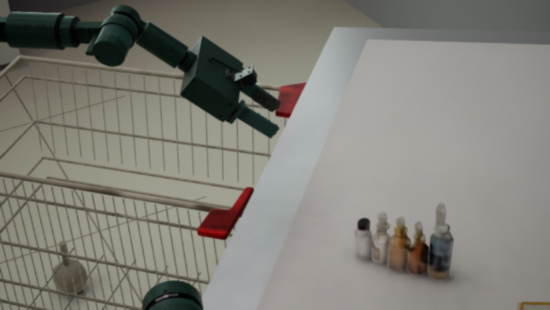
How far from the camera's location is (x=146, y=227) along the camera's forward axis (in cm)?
333.4

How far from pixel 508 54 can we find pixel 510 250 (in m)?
0.726

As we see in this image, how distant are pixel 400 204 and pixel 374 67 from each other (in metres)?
0.545

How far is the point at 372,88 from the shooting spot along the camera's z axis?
234.9 cm

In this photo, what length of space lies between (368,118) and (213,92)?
1.753ft

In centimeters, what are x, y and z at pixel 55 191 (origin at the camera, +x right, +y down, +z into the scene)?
(-70.7, 11.6, 355.6)

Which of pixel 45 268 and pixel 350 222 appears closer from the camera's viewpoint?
pixel 350 222

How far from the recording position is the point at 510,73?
92.62 inches

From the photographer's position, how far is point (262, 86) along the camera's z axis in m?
2.481

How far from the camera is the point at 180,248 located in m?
3.223

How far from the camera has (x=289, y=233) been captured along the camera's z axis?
1920mm

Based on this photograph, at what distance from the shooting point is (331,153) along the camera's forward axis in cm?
213.8

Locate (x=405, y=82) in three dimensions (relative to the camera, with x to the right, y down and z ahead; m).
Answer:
(0.279, -0.155, 2.361)

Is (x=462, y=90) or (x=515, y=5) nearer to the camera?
(x=462, y=90)

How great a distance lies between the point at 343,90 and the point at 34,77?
831mm

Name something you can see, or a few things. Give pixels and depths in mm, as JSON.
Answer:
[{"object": "shopping trolley", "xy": [218, 219], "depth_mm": 2010}, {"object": "dropper bottle", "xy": [399, 260], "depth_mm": 1790}]

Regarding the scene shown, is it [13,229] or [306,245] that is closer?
[306,245]

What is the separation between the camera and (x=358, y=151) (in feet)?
6.999
